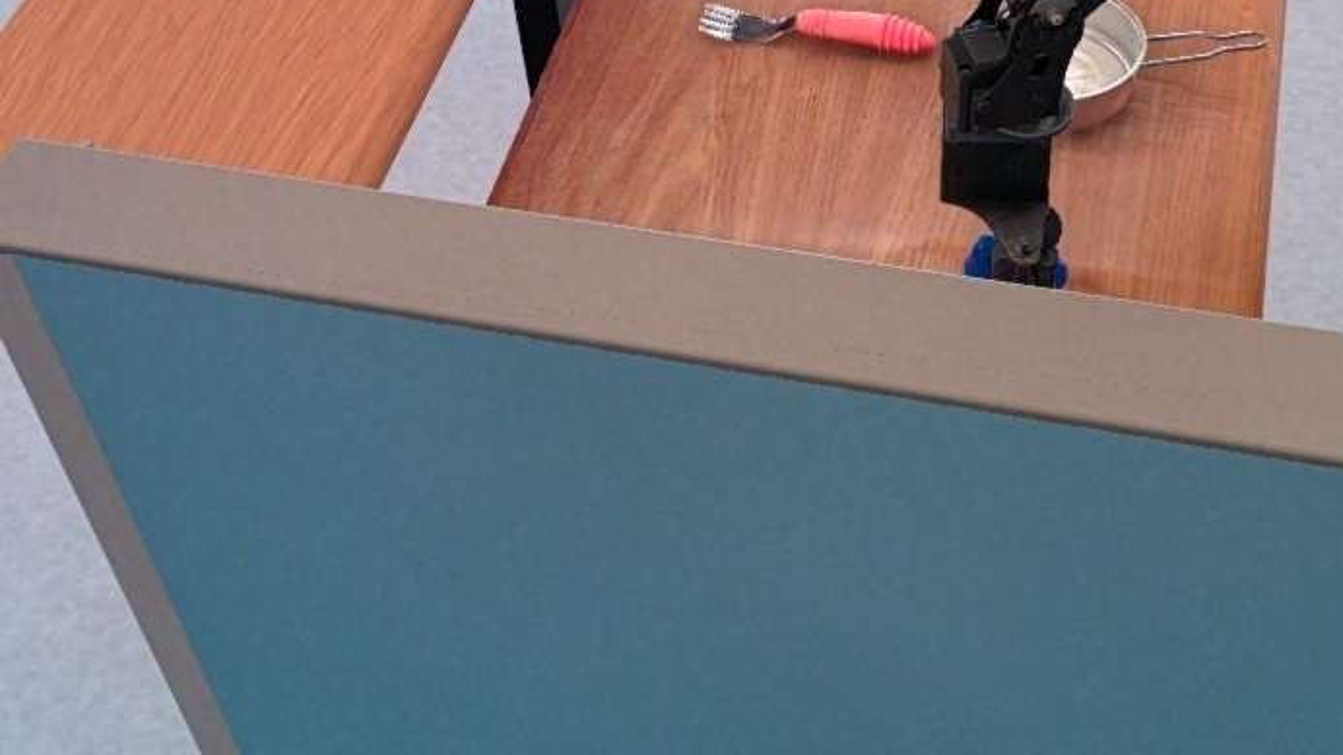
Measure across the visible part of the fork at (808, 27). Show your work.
Actual size ≈ 13.2 cm
Endpoints: (700, 20), (931, 36)
Size in pixels = √((931 - 700)² + (36 - 20)²) = 232 px
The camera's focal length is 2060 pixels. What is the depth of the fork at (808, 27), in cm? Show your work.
Distance = focal length × actual size / size in pixels = 2060 × 13.2 / 232 = 117.2 cm
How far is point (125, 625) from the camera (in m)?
1.663
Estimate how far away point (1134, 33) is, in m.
1.116
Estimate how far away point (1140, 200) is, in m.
1.058
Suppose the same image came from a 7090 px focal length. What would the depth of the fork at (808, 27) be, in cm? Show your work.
Distance = focal length × actual size / size in pixels = 7090 × 13.2 / 232 = 403.4 cm
